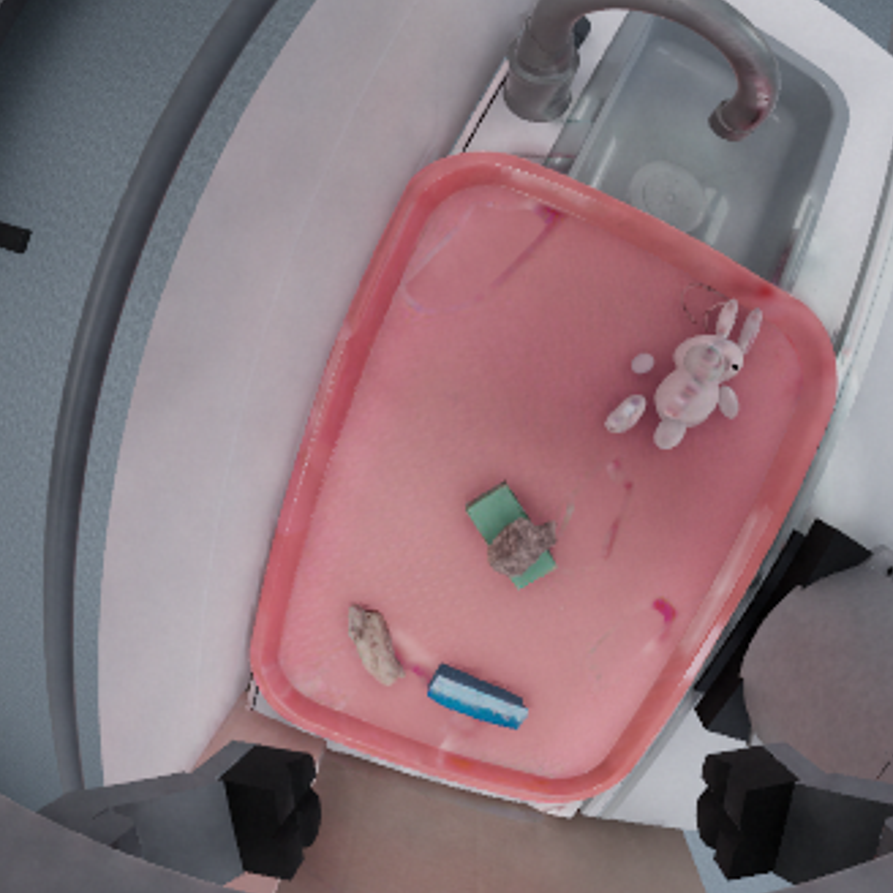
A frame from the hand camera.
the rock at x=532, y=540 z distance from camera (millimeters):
292
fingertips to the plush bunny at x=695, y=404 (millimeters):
246
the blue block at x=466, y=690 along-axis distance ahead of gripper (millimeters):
256
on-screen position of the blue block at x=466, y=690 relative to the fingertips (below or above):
above
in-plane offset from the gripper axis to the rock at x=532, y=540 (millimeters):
right by 15 and up by 35
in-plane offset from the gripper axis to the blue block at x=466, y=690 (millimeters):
left by 26 and down by 69
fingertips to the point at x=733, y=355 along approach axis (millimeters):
185
